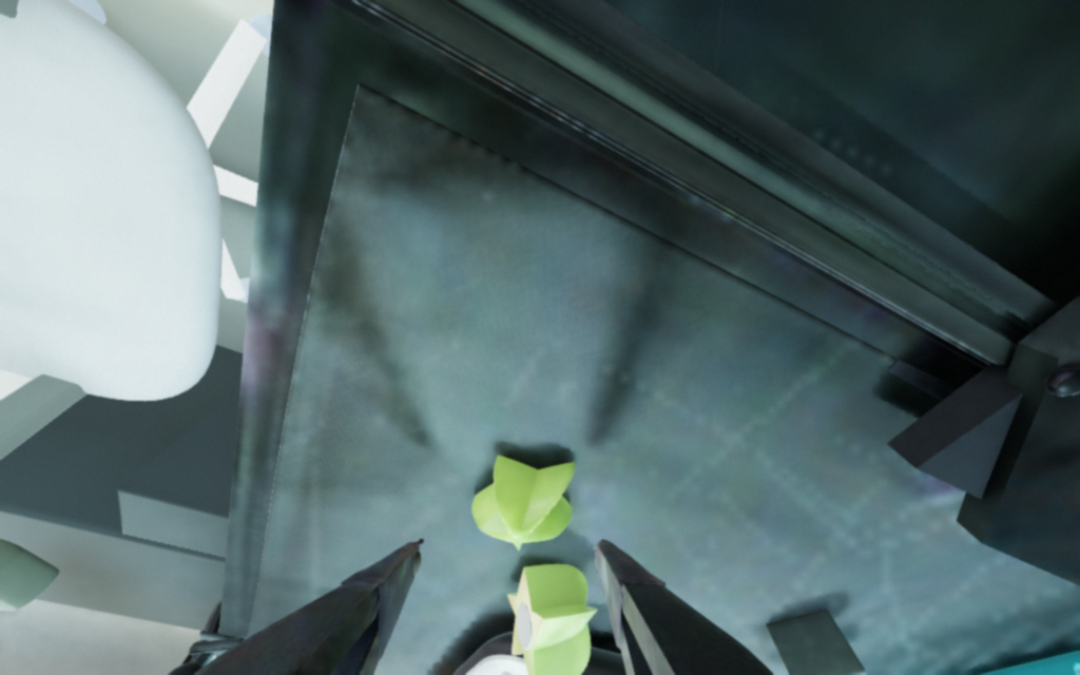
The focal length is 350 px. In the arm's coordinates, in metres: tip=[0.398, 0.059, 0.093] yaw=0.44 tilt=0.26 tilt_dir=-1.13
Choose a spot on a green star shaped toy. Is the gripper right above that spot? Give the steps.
Green star shaped toy: pixel (541, 510)
Spot straight below the gripper: (509, 533)
Gap right in the image: about 0.013 m
Gap up in the image: about 0.006 m
Image right, in the arm's axes = (cos(yaw), sin(yaw)) = (cos(0.44), sin(0.44)) = (0.905, 0.426)
Image up, in the arm's axes = (-sin(yaw), cos(yaw)) = (-0.426, 0.905)
Move = gap right * image right + gap up * image up = 0.013 * (0.905, 0.426) + 0.006 * (-0.426, 0.905) = (0.009, 0.011) m
New position = tip + move = (0.398, 0.059) + (0.009, 0.011) = (0.407, 0.070) m
Length of the move = sqrt(0.009^2 + 0.011^2) = 0.014 m
Lined up (within 0.02 m)? 0.014 < 0.02, so yes
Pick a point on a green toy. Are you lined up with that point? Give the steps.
Green toy: pixel (543, 589)
Spot straight below the gripper: (509, 533)
Gap right in the image: about 0.014 m
Gap up in the image: about -0.061 m
Image right, in the arm's axes = (cos(yaw), sin(yaw)) = (cos(0.44), sin(0.44)) = (0.905, 0.426)
Image up, in the arm's axes = (-sin(yaw), cos(yaw)) = (-0.426, 0.905)
Move = gap right * image right + gap up * image up = 0.014 * (0.905, 0.426) + (-0.061) * (-0.426, 0.905) = (0.039, -0.049) m
New position = tip + move = (0.398, 0.059) + (0.039, -0.049) = (0.437, 0.010) m
Length of the move = sqrt(0.039^2 + (-0.049)^2) = 0.063 m
Lined up (within 0.02 m)? 0.063 >= 0.02, so no
